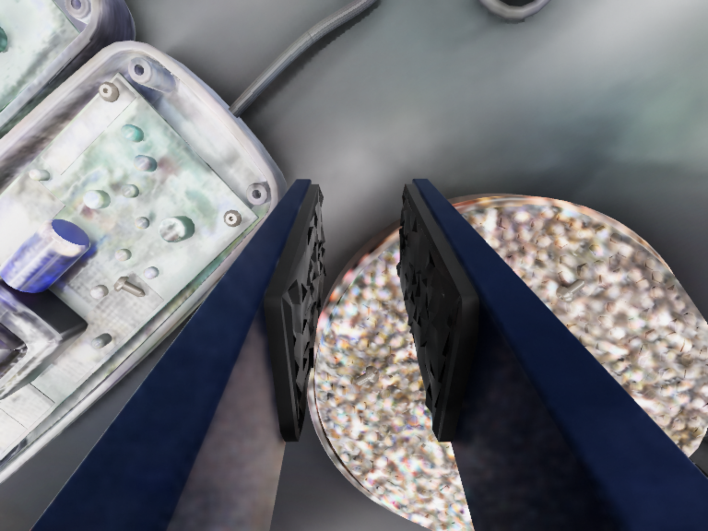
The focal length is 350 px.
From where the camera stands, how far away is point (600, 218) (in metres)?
0.109

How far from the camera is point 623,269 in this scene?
10.8 centimetres

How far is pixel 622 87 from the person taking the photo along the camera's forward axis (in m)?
0.119

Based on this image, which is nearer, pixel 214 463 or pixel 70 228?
pixel 214 463

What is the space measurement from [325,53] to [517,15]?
62mm

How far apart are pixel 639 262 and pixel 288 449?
0.515ft

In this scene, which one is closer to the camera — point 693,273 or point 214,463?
point 214,463

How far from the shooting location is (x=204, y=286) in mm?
115

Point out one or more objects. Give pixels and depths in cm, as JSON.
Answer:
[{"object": "case output cable", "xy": [346, 10], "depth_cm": 10.7}, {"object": "screw", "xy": [576, 286], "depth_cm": 10.7}]

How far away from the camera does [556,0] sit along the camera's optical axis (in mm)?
113

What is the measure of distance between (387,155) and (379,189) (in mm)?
12

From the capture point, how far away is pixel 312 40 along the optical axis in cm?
10.7

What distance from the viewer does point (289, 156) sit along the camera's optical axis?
128 mm

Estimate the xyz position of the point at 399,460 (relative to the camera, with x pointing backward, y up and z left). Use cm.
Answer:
(-13.2, -7.3, -1.7)

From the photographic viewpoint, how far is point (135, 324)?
121mm

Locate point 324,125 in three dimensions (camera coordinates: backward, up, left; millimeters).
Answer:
(-125, 50, 10)

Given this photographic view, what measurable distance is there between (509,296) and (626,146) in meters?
0.125
